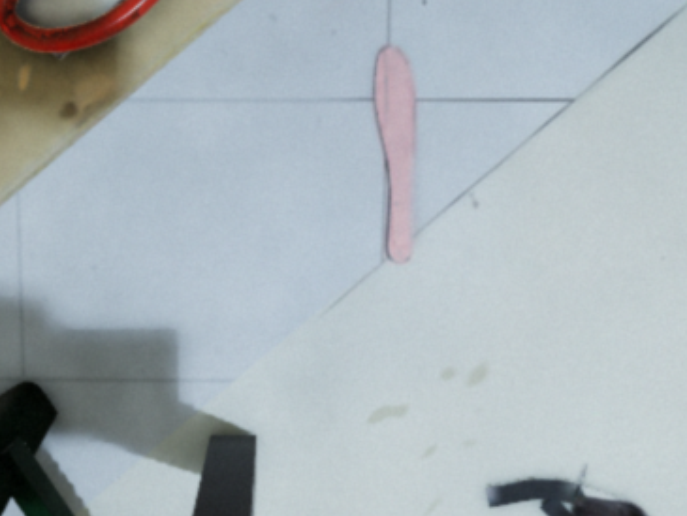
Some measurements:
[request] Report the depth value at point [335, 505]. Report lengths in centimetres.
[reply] Roughly 110.0 centimetres
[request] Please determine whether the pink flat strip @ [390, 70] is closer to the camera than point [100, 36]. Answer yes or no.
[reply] No
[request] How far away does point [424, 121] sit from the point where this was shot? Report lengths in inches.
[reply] Roughly 41.5 inches
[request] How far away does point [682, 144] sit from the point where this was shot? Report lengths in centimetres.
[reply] Roughly 107.7 centimetres
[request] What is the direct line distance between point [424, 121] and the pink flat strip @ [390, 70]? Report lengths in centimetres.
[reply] Roughly 6.6 centimetres
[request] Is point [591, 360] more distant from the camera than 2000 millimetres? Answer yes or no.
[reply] No
